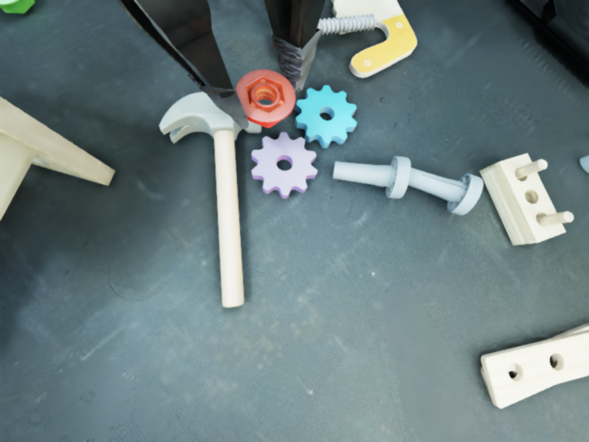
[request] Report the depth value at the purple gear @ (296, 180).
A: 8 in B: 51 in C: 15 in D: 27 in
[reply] A
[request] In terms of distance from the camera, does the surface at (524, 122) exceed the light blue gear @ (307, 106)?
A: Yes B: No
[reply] A
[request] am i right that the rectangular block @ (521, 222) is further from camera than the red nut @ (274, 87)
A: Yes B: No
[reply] A
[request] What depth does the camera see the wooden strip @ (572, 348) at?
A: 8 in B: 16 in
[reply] A
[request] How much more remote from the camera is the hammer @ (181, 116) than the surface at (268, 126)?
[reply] 1 in
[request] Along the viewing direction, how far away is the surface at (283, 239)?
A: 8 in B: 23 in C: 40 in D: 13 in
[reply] A
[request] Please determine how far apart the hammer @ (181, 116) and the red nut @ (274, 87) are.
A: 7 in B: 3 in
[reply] B
